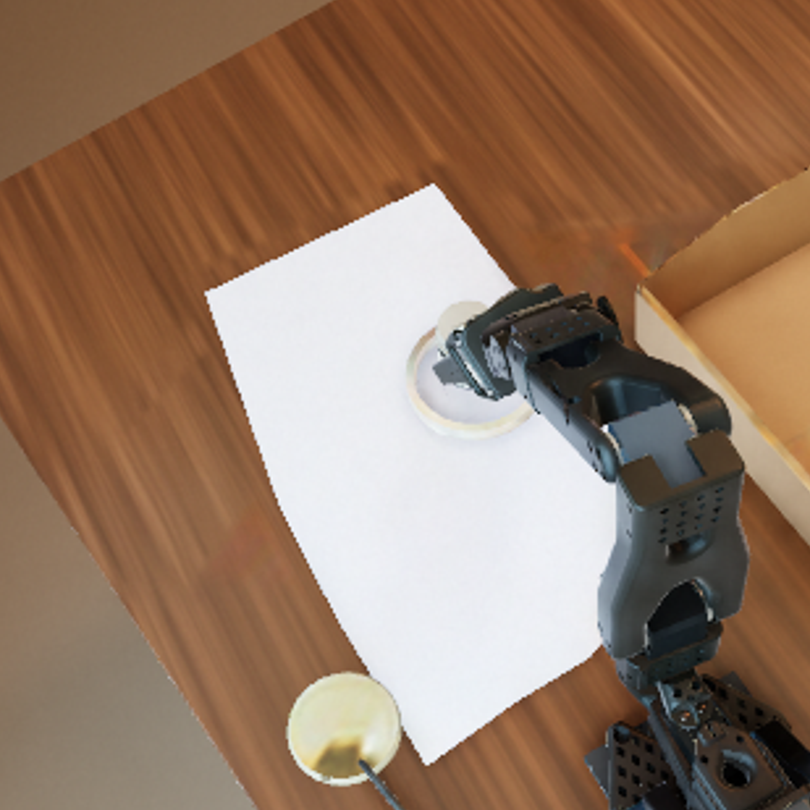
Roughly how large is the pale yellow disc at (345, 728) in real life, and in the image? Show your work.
Actual size ≈ 6.5 cm
Edges: (288, 728), (401, 728)
Size in the image = 401 - 288 = 113 px
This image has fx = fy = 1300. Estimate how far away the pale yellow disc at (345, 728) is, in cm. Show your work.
Depth = focal length · actual size / size in the image = 1300 · 6.5 / 113 = 74.8 cm
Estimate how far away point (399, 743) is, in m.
0.742
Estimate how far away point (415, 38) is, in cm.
101.0
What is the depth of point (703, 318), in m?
0.862
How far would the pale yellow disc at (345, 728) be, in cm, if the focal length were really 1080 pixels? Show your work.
Depth = focal length · actual size / size in the image = 1080 · 6.5 / 113 = 62.1 cm
